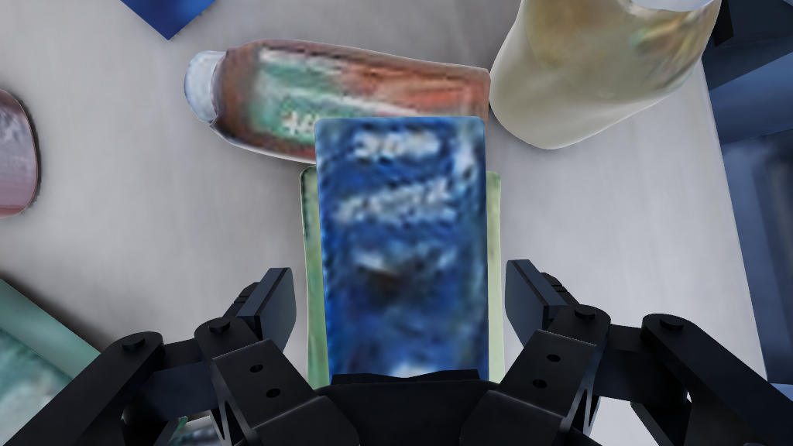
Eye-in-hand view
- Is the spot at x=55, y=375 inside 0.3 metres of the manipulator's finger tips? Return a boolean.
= true
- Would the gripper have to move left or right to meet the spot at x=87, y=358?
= left
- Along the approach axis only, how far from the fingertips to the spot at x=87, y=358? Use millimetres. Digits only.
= 68
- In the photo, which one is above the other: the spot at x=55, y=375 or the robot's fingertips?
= the robot's fingertips
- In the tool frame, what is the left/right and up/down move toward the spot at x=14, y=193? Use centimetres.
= 22.4 to the left, then 1.2 up
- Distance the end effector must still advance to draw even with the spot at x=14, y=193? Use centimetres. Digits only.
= 10.2
